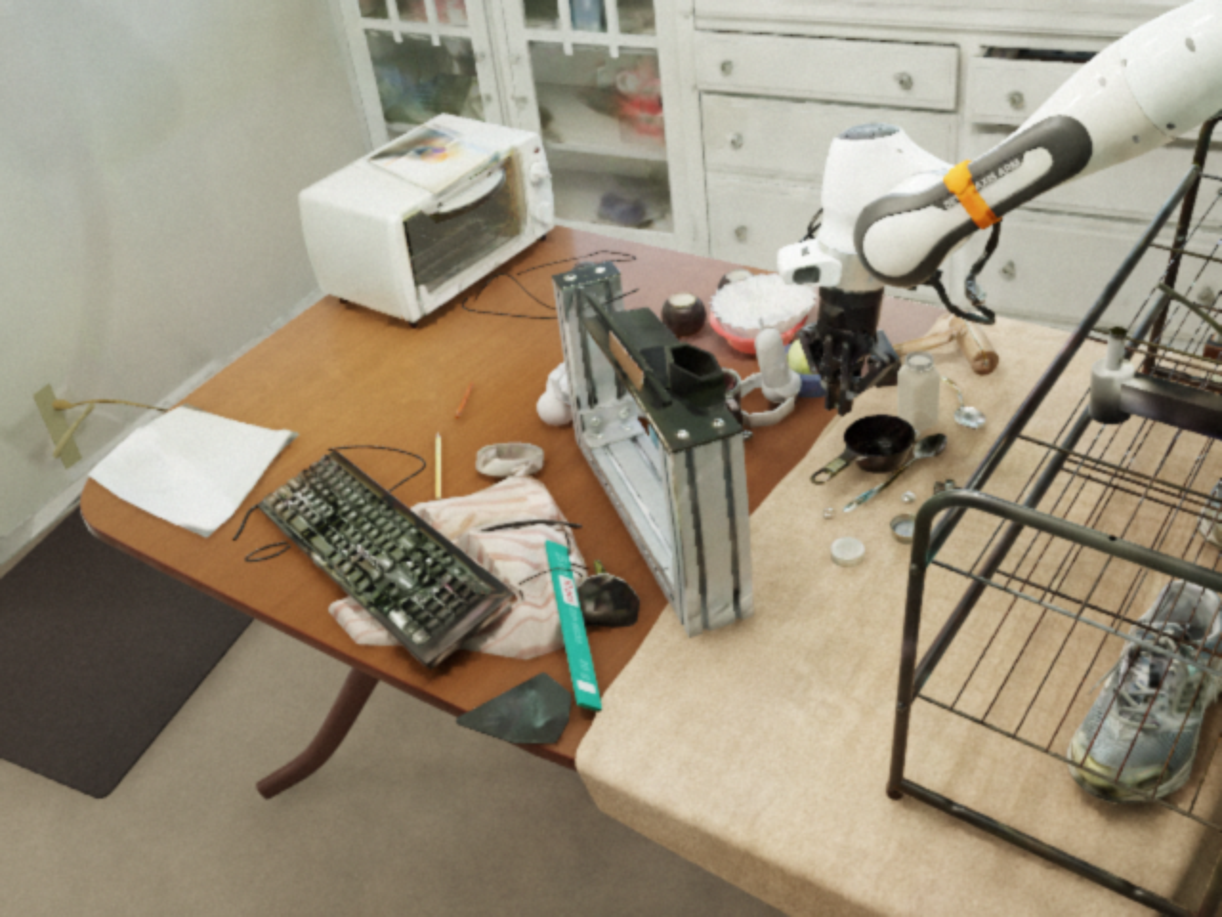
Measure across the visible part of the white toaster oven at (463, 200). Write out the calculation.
True size ≈ 44.1 cm
Edge pixels: (317, 281), (545, 156)
Size in the image = sqrt((545 - 317)^2 + (281 - 156)^2) = 260 px
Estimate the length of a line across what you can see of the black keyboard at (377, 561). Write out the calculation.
True size ≈ 13.5 cm
Edge pixels: (348, 593), (419, 517)
Size in the image = sqrt((419 - 348)^2 + (593 - 517)^2) = 104 px
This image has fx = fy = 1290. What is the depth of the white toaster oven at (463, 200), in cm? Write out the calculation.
Distance = focal length * true size / size in the image = 1290 * 44.1 / 260 = 218.8 cm
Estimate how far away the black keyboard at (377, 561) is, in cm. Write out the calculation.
Distance = focal length * true size / size in the image = 1290 * 13.5 / 104 = 167.5 cm
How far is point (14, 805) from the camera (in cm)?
238.2
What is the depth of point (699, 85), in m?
3.179
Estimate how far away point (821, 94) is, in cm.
304.8
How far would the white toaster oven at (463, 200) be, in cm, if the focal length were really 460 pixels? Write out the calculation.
Distance = focal length * true size / size in the image = 460 * 44.1 / 260 = 78.0 cm
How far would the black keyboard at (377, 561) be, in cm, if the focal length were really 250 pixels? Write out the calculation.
Distance = focal length * true size / size in the image = 250 * 13.5 / 104 = 32.5 cm
